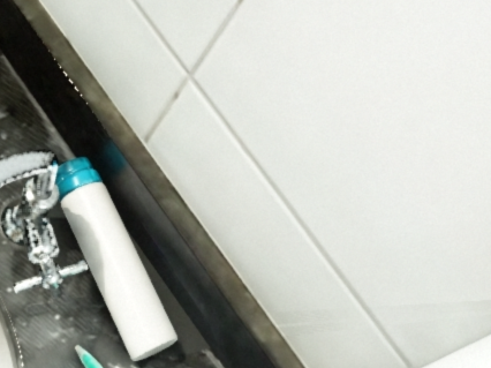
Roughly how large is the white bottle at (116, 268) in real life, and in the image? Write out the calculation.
Real span ≈ 14.5 cm
Edges: (79, 188), (156, 352)
Apparent span = sqrt((156 - 79)^2 + (352 - 188)^2) = 181 px
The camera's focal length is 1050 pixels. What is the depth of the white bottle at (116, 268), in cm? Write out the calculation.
Distance = focal length * real span / apparent span = 1050 * 14.5 / 181 = 84.1 cm
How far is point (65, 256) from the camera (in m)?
0.866
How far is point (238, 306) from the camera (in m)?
0.808
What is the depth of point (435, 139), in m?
0.587
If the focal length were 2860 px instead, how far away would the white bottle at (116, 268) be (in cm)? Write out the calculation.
Distance = focal length * real span / apparent span = 2860 * 14.5 / 181 = 229.1 cm
